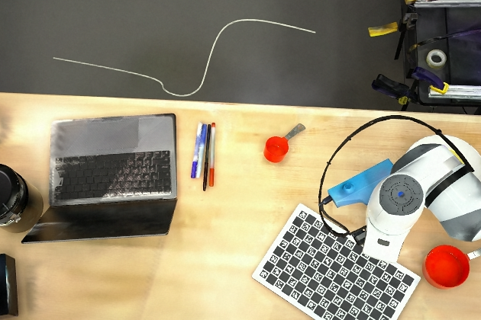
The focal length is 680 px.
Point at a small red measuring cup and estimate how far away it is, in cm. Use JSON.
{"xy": [275, 152], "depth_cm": 157.6}
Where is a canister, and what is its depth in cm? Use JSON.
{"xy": [2, 193], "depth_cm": 145.0}
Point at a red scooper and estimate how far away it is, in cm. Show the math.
Position in the image: (437, 266)
Edge pixels: (454, 246), (454, 287)
Apparent size = 287 - 246 = 41 px
True size ≈ 8.9 cm
Depth = focal length · true size / apparent size = 680 · 8.9 / 41 = 147.6 cm
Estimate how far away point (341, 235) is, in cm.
131.8
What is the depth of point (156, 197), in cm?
156.5
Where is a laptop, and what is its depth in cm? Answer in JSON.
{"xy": [135, 193], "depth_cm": 157.1}
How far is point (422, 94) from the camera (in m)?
1.65
